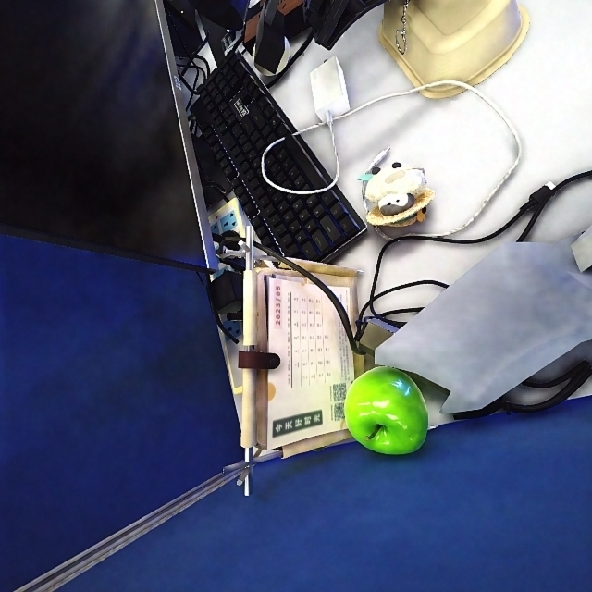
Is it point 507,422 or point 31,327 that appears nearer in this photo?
point 507,422

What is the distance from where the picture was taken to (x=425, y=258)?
1.044 feet

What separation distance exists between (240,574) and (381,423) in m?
0.147

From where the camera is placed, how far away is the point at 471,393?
0.241 meters

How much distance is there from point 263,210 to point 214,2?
0.726 ft

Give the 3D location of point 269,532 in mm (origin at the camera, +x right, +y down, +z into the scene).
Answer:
(-19, 168, 193)

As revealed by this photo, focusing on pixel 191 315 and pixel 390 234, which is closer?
pixel 390 234

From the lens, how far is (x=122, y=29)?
1.126 feet

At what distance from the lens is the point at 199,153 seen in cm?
50.6

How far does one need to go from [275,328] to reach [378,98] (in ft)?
1.119

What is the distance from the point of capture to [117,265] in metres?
0.384

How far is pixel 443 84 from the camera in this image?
0.317 m

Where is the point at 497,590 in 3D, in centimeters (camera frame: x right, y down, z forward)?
(7.2, 10.5, 9.7)

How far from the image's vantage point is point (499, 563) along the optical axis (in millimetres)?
107

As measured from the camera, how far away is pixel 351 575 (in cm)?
12.7

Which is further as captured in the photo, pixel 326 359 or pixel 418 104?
pixel 418 104

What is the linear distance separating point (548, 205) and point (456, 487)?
26.9 centimetres

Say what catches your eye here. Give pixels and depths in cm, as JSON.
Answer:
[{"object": "black cable", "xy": [337, 304], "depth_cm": 25.7}, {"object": "white charger", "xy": [325, 107], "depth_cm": 38.3}, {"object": "white cable", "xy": [518, 141], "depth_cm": 27.3}, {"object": "plush toy", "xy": [407, 198], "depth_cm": 28.8}, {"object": "black cables", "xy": [583, 372], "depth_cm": 23.4}]
